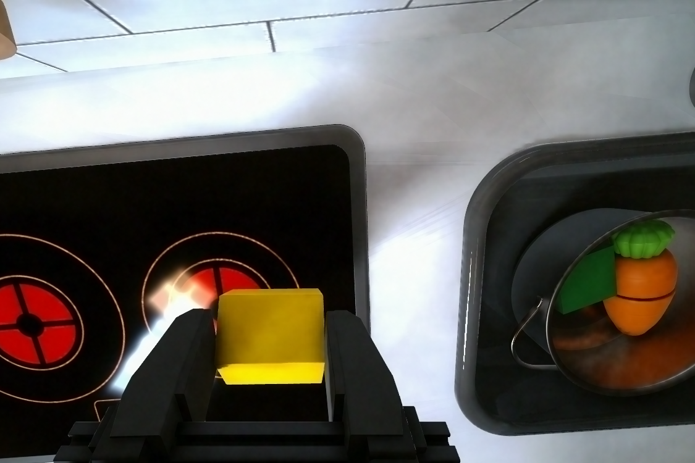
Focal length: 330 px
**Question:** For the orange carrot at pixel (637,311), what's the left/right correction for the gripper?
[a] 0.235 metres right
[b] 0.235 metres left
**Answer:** a

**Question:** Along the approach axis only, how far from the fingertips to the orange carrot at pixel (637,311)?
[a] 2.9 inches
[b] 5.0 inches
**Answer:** a

